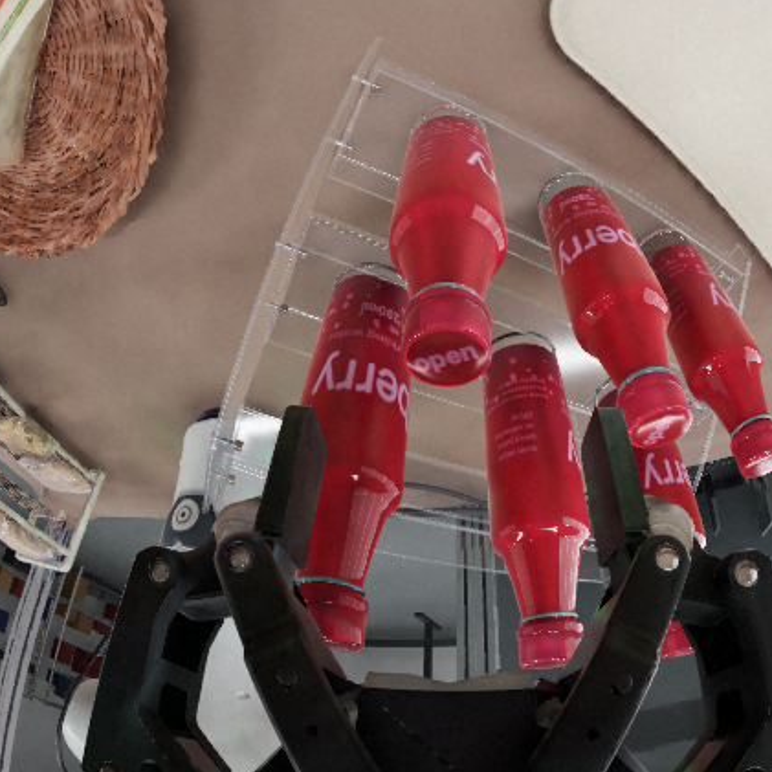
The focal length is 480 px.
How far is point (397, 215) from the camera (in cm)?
18.3
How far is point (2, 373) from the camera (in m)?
0.449
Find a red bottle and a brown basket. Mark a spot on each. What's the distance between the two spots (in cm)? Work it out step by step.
Red bottle: pixel (534, 397), depth ~ 24.8 cm
Brown basket: pixel (79, 219), depth ~ 26.2 cm
Difference in the image plane ~ 32.7 cm
Depth difference = 26.2 - 24.8 = 1.4 cm
Distance = sqrt(difference in the image plane**2 + depth difference**2) = sqrt(32.7**2 + 1.4**2) = 32.7 cm
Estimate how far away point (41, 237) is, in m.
0.266
